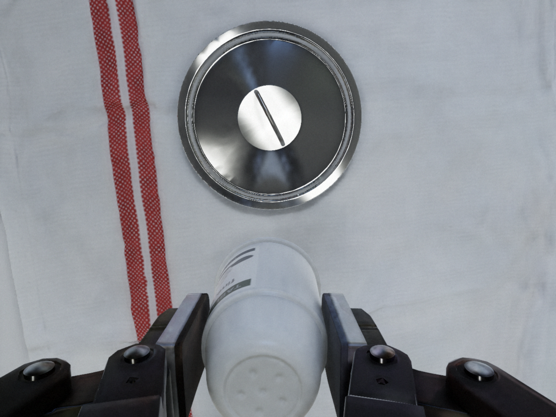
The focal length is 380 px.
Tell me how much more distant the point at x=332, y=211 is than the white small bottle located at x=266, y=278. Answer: approximately 100 millimetres
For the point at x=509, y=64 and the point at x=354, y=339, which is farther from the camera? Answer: the point at x=509, y=64
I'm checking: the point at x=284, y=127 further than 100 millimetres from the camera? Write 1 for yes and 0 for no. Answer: 1
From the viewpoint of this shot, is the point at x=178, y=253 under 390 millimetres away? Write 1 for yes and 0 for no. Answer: 1
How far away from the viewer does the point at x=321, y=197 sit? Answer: approximately 219 millimetres
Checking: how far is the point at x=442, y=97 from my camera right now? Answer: approximately 212 millimetres
